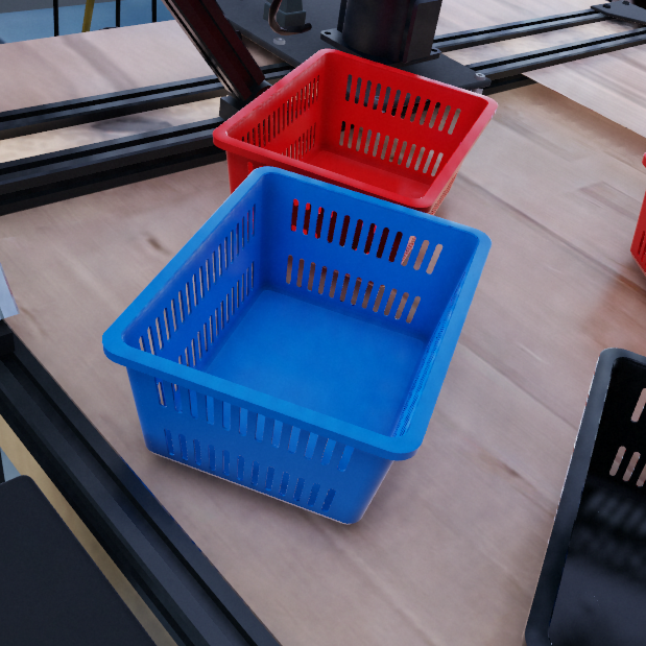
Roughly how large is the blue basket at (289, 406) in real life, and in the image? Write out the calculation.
Actual size: about 11.6 cm
Opposite edges: (148, 284), (441, 387)
Apparent size = sqrt((441 - 148)^2 + (387 - 284)^2) = 311 px
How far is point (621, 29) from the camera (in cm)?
79.6
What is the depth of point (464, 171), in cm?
56.1
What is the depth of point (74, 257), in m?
0.424
